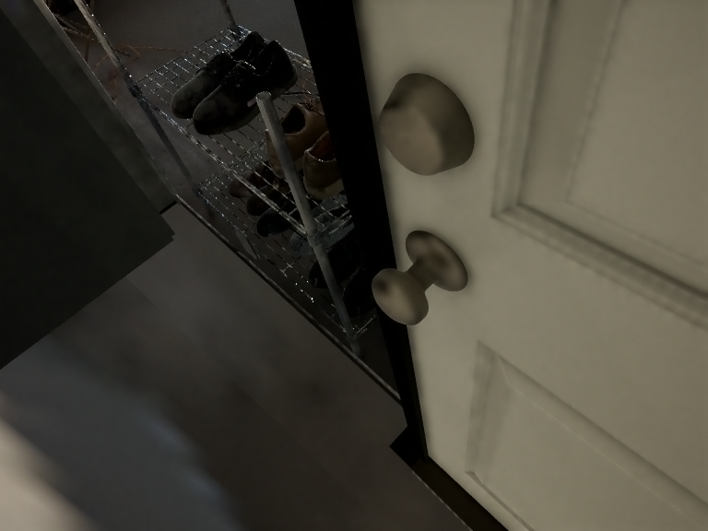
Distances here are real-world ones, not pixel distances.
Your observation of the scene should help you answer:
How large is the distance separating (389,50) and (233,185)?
1.419 m

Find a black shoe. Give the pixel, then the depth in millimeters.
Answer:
(266, 72), 1139 millimeters

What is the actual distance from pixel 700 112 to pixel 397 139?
14.8 centimetres

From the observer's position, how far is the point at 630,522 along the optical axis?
1.507ft

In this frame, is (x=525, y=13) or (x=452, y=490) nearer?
(x=525, y=13)

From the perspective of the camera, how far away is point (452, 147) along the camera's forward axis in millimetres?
251

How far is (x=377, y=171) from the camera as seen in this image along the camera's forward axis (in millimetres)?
346

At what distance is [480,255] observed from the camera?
33.0 cm

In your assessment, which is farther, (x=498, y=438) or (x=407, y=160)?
(x=498, y=438)

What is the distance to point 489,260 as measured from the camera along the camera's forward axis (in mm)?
326

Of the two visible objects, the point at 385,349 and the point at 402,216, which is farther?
the point at 385,349

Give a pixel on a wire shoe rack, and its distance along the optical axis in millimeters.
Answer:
(263,100), 644 millimeters

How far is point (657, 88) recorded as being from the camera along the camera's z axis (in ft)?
0.543

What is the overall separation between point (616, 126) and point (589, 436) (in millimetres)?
315

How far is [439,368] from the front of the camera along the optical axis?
58.3 centimetres

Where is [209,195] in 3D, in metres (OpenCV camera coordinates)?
(-0.605, -0.292, 1.892)

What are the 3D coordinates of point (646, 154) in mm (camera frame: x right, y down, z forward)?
(120, -46, 186)

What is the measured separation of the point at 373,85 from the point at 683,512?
0.408 m

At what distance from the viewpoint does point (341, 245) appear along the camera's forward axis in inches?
51.13
